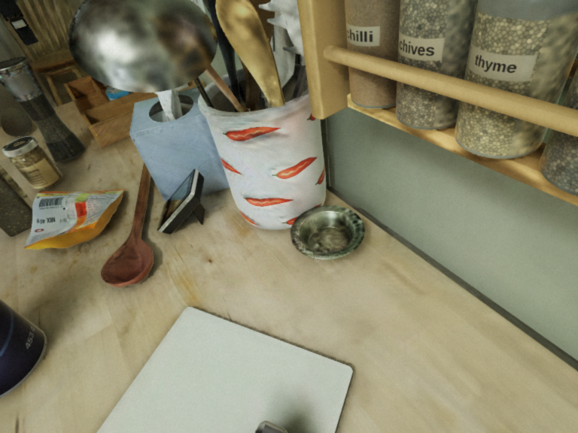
which of the wooden spoon near column 125, row 258 and the small jar near column 47, row 174 does the camera see from farther away
=> small jar
Say whether pixel column 431, row 189 is located less than 6.1 inches from the camera that shot this. Return a boolean.
=> False
Which is farther away in this picture, the pepper grinder near column 13, row 75 or the steel ladle near column 106, row 47?
=> pepper grinder
How far from the camera would you say pixel column 223, row 152 is, in inches? Number only.
=> 15.8
How far does pixel column 349, row 392 lie from the point of view of this shot, in inches? Number only.
=> 12.0
In this picture, how far from the camera is pixel column 260, row 156, in inches? Number only.
=> 15.0
Length of the straight line joining the pepper grinder near column 13, row 75 and the steel ladle near column 106, row 47, in inches? Number only.
=> 21.5
For this image, is pixel column 223, row 264 less than 33 inches away from the camera? Return a boolean.
=> True
